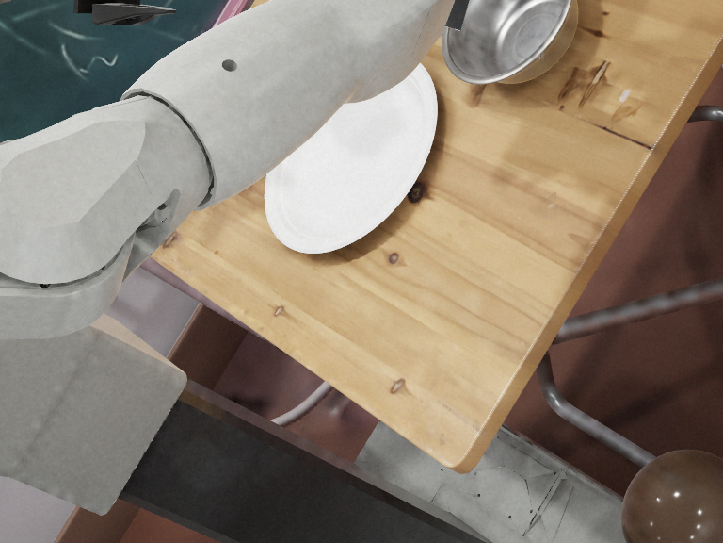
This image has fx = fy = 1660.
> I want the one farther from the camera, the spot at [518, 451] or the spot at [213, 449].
The spot at [518, 451].
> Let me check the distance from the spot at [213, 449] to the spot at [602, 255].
I get 0.44 m.
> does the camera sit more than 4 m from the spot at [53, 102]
no
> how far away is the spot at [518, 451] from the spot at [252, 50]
0.99 m or so.
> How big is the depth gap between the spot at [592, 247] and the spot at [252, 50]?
By about 0.34 m.
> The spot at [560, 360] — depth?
I'd say 2.34 m.
